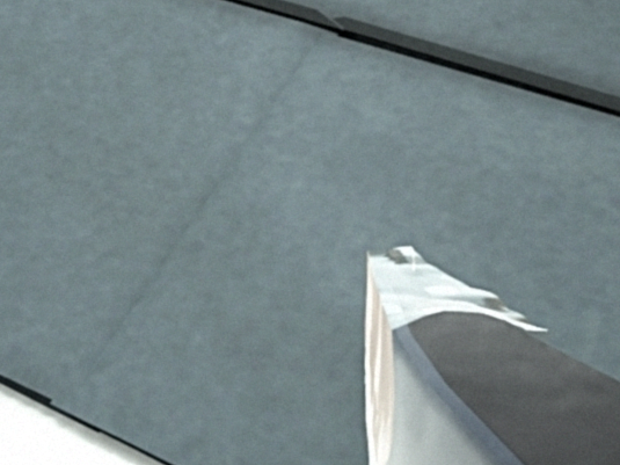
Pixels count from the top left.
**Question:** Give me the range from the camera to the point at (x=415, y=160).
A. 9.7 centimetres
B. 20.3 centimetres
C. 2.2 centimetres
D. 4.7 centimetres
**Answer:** B

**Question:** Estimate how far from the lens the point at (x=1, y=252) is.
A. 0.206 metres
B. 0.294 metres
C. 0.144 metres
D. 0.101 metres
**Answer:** A

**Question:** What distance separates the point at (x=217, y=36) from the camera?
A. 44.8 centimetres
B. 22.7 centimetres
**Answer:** B

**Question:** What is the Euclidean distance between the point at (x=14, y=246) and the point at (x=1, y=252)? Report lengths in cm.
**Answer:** 0.2 centimetres.

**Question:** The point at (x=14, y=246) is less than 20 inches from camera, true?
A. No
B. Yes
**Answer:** B

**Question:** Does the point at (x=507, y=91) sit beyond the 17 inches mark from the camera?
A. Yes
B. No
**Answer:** B

